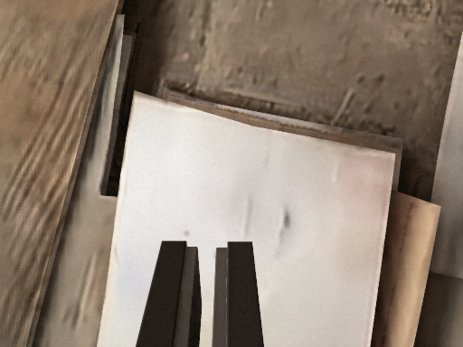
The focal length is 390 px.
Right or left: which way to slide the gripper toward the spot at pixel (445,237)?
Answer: right
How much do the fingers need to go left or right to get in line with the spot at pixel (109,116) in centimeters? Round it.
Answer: left: 7
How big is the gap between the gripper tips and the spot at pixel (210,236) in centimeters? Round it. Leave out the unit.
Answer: 10
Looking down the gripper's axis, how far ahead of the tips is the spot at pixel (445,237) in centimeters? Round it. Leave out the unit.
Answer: 8
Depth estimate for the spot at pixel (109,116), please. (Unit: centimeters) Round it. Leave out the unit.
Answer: 24
